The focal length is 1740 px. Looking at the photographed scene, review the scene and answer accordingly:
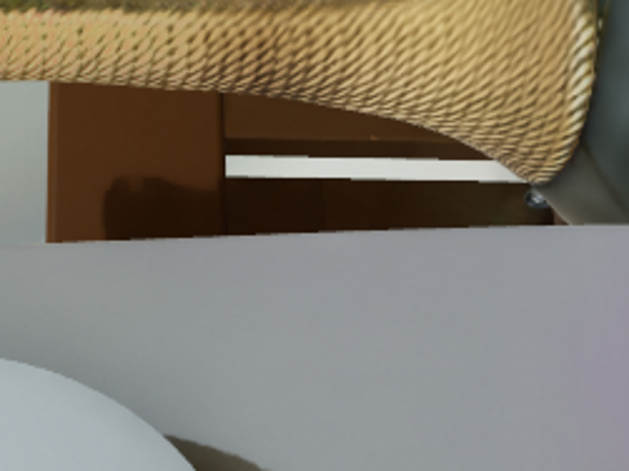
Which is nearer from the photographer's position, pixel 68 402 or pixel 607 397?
pixel 68 402

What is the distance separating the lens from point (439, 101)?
0.61m

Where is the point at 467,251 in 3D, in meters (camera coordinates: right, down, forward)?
(0.020, 0.002, 0.227)

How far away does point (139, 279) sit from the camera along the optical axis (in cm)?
21.5

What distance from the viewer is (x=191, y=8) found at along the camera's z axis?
0.60 m

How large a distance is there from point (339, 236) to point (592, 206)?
406 mm

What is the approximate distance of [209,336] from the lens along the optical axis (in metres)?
0.21

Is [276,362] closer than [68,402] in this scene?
No

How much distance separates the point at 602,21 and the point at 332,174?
0.80m

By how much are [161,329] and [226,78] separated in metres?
0.40

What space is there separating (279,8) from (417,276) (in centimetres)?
38.8

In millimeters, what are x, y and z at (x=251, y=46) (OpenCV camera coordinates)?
(-22, -66, 601)

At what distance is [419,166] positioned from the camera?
1.40 meters

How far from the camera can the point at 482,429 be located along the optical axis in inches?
8.19

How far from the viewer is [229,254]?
0.22 meters

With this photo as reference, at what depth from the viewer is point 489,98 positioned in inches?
23.89

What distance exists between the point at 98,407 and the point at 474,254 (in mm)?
68

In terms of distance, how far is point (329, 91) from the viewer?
0.61m

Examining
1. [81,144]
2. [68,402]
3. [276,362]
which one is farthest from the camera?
[81,144]

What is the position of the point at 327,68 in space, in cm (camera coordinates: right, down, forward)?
(0.4, -5.8, 60.6)

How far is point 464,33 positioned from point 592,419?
0.40 meters

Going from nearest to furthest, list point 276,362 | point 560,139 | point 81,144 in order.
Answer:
point 276,362
point 560,139
point 81,144
